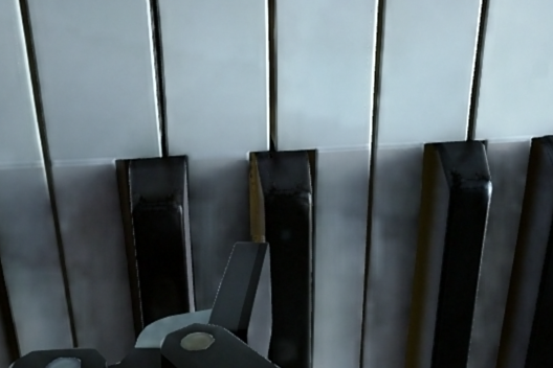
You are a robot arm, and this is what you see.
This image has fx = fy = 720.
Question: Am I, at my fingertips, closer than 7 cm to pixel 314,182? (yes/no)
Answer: yes

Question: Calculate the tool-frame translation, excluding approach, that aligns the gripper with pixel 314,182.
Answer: left: 3.3 cm / up: 1.7 cm

